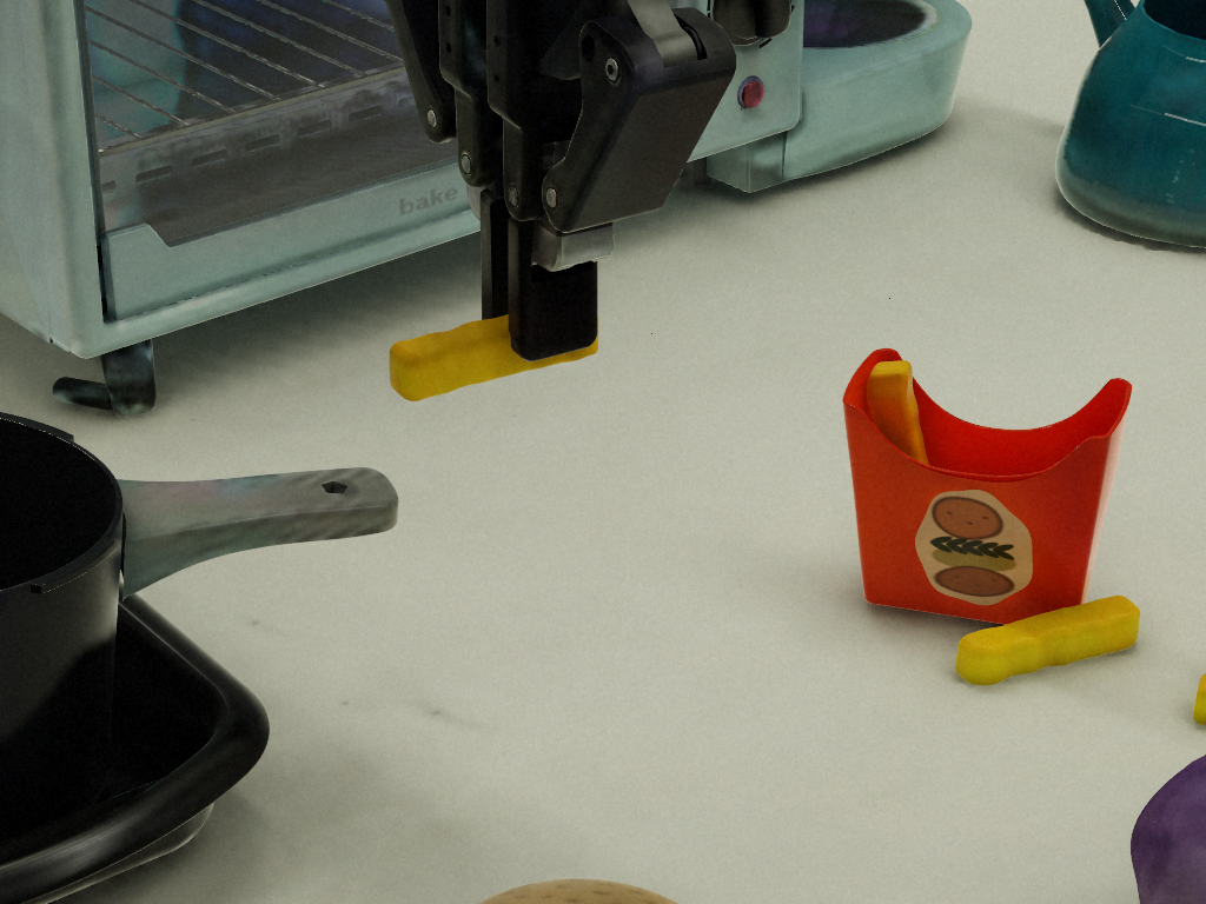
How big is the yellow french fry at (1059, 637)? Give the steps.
True size ≈ 5.5 cm
Edges: (955, 665), (1139, 616)
Apparent size = √((1139 − 955)² + (665 − 616)²) = 190 px
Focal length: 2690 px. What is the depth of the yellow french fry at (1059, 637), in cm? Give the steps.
Depth = focal length × true size / apparent size = 2690 × 5.5 / 190 = 77.9 cm
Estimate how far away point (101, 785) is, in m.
0.669
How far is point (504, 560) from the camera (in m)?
0.800
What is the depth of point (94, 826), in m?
0.627
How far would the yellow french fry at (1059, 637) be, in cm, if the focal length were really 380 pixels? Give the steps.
Depth = focal length × true size / apparent size = 380 × 5.5 / 190 = 11.0 cm
